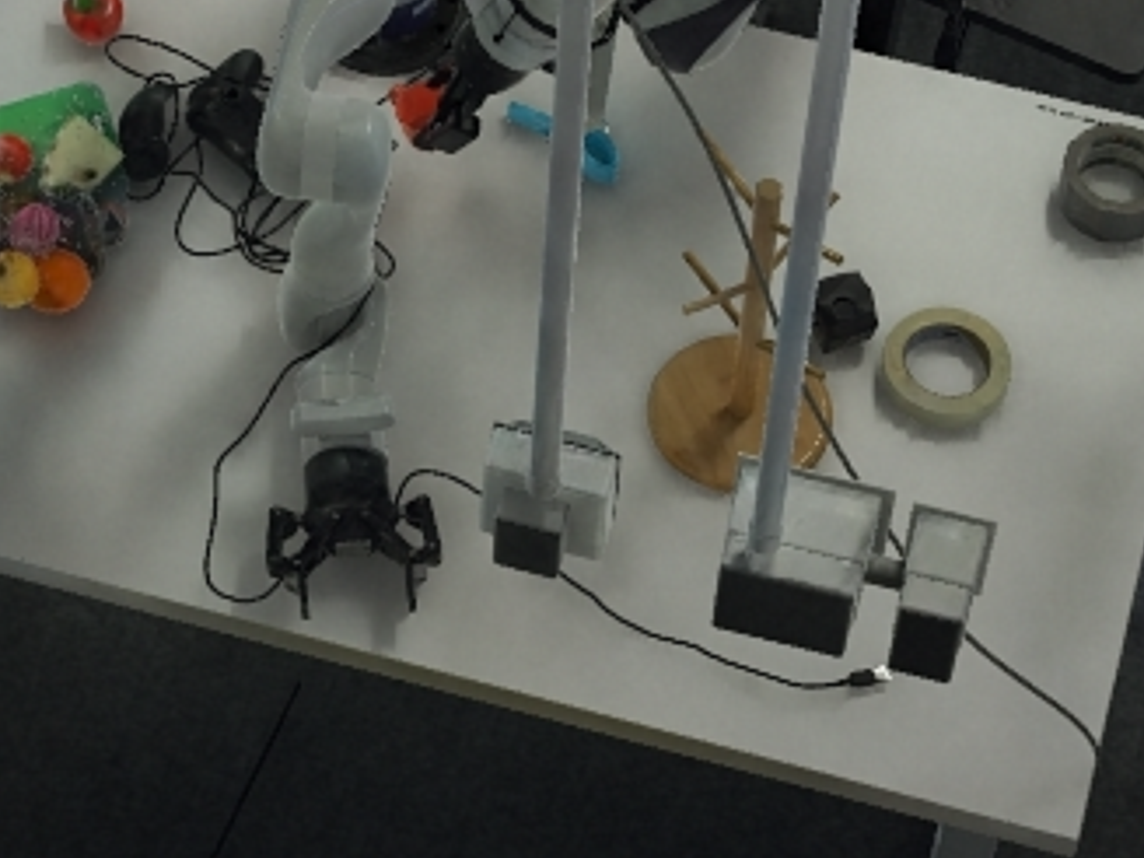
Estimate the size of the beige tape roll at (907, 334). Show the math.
Real size ≈ 11.6 cm
Edges: (881, 365), (1011, 365)
Apparent size = 1011 − 881 = 130 px
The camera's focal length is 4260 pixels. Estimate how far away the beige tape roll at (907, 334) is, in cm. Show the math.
Depth = focal length × real size ÷ apparent size = 4260 × 11.6 ÷ 130 = 380.1 cm
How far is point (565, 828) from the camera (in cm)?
440.7
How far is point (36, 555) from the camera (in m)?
3.737
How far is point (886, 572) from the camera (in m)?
3.351
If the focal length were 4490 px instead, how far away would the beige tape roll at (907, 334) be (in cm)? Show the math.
Depth = focal length × real size ÷ apparent size = 4490 × 11.6 ÷ 130 = 400.6 cm
